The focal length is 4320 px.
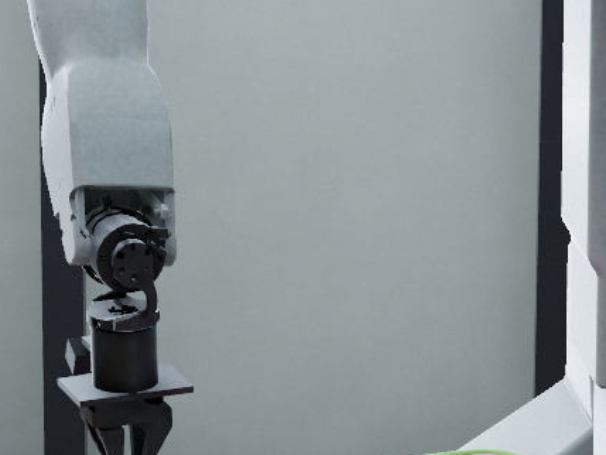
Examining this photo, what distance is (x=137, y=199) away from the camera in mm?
3746

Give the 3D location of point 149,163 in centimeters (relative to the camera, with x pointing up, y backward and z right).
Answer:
(5.5, -368.0, -13.1)

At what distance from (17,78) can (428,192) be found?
51.7 cm

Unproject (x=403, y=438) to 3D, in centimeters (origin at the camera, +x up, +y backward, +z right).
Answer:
(-26.1, -534.0, 12.4)

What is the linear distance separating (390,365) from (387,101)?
0.34 m

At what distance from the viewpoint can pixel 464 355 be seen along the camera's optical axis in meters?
5.31

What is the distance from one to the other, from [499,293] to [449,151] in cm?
18.9

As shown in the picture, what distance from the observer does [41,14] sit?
12.266 ft

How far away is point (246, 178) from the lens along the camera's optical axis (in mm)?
5250

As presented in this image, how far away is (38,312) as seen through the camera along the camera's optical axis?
5302mm

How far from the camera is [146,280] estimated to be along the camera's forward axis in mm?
3653

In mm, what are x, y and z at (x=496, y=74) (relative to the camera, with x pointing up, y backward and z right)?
(185, -5209, 233)

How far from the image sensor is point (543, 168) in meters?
5.19

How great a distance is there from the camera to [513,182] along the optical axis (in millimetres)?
5246

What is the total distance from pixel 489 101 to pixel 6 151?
1.933 feet

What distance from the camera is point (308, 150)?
17.189 ft

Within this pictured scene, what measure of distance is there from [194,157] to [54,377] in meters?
0.32

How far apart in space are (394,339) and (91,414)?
64.85 inches
